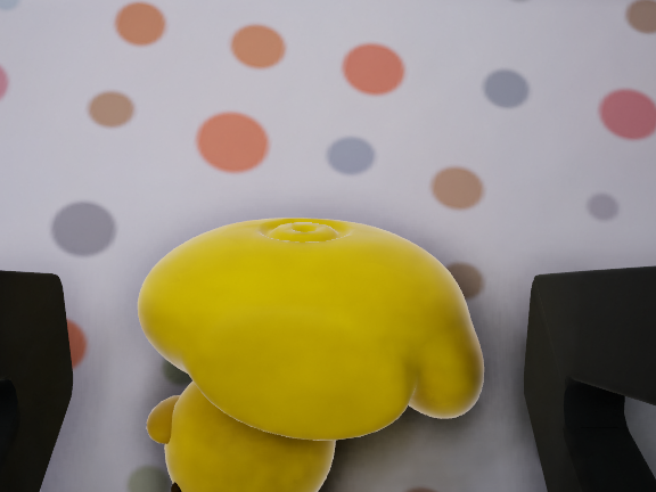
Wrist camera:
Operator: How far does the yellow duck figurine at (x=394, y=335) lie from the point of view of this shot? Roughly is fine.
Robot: Looks like 7 centimetres.
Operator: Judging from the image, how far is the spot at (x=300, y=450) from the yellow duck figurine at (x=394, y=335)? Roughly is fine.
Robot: I get 2 centimetres.
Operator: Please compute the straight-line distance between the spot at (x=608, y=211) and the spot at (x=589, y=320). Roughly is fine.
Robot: Just about 4 centimetres.
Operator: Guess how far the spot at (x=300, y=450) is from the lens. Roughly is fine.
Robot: Looks like 8 centimetres.
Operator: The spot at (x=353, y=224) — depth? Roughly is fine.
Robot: The depth is 9 centimetres.
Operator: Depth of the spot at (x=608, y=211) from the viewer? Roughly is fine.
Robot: Around 11 centimetres.
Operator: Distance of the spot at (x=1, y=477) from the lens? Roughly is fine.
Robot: Somewhere near 7 centimetres.
